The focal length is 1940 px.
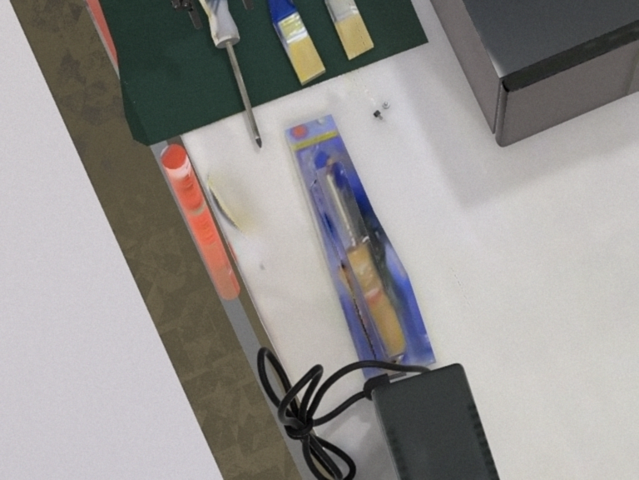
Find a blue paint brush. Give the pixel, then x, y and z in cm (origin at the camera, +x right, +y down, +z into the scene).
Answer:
(283, 14), at (-3.8, -23.9, 205.9)

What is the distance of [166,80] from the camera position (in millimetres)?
2056

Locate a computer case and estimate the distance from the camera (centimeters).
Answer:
(572,69), 186.1 centimeters

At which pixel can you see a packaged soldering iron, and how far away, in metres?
(357, 260), 1.978 metres

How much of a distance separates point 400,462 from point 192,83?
1.629ft

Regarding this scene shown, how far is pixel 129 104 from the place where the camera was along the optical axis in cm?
205.1

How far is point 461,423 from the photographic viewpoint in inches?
71.11

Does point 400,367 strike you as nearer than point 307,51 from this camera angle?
Yes

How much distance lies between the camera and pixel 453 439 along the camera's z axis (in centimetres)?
180.3

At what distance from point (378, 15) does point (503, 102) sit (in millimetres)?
236

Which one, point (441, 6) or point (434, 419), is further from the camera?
point (441, 6)

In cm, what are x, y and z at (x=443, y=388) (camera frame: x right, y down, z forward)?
(11.7, 13.9, 181.5)

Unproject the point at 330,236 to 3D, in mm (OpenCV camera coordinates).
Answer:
(12, -4, 2003)

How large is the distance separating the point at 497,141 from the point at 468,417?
342mm

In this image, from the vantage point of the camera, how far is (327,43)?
6.750 ft

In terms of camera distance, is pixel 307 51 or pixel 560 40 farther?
pixel 307 51

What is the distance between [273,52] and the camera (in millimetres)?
2058

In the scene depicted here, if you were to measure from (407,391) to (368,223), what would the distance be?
0.248 m

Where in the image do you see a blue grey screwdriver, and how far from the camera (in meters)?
(219, 27), 2.039 meters

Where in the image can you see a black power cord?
(419, 368)

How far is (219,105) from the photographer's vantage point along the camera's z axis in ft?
6.713

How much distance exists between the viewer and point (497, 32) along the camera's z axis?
6.123 ft
